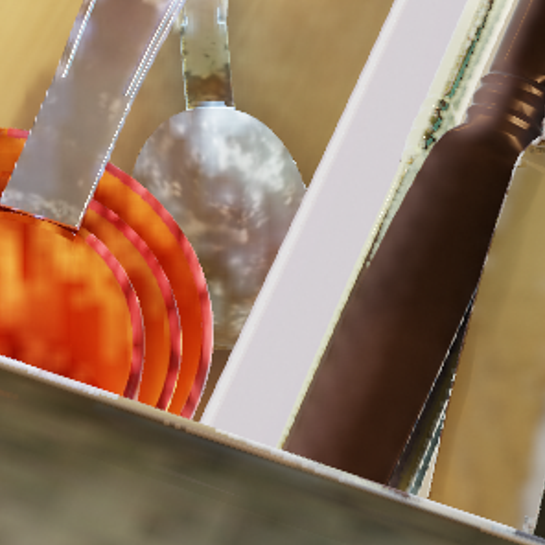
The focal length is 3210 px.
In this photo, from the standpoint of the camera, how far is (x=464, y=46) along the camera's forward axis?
1.995 ft

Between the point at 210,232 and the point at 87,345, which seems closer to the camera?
the point at 87,345

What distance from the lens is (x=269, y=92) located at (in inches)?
24.61

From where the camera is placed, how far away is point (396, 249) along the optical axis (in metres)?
0.579

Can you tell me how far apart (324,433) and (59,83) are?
0.076 m

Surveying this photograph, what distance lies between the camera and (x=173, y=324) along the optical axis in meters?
0.537

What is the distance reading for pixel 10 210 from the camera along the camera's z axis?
0.558 m

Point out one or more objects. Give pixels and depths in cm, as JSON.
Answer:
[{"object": "red measuring cup", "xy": [69, 293], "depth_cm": 55.7}, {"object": "knife", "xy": [514, 312], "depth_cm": 56.7}]

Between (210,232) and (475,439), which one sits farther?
(210,232)

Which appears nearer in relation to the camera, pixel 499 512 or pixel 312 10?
pixel 499 512

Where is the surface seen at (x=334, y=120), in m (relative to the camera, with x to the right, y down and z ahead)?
(0.012, -0.029, 0.622)

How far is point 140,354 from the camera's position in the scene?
1.733 feet

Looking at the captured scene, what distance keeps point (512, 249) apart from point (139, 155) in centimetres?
7.5

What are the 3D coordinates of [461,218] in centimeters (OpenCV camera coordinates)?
(3.4, -1.0, 58.3)

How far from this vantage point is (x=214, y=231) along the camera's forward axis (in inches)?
23.77

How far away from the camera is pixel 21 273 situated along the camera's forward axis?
559 mm

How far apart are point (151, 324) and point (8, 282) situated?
0.030 meters

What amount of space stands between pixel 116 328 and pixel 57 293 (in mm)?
18
